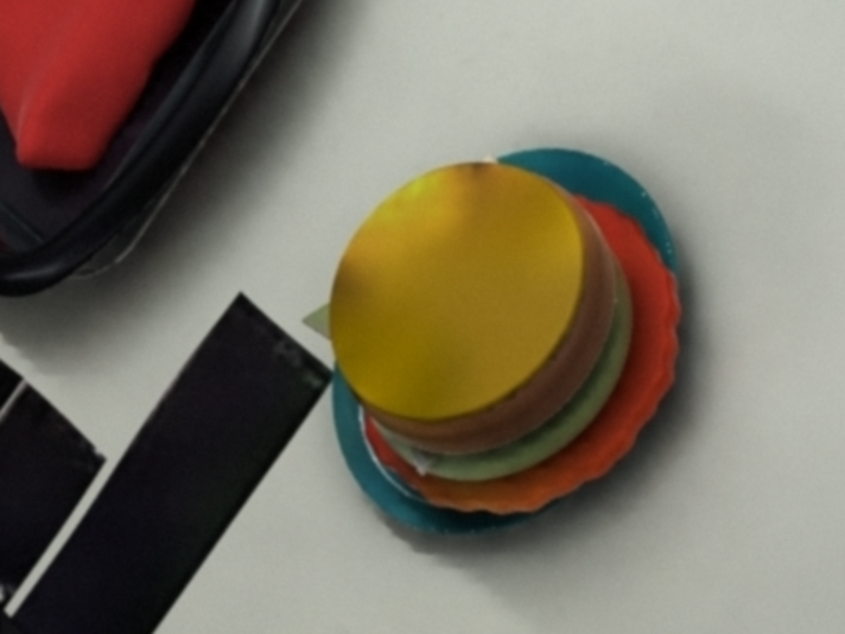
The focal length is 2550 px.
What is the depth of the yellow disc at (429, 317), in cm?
57.1
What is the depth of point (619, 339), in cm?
56.7
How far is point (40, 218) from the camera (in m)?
0.761
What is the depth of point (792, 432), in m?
0.555
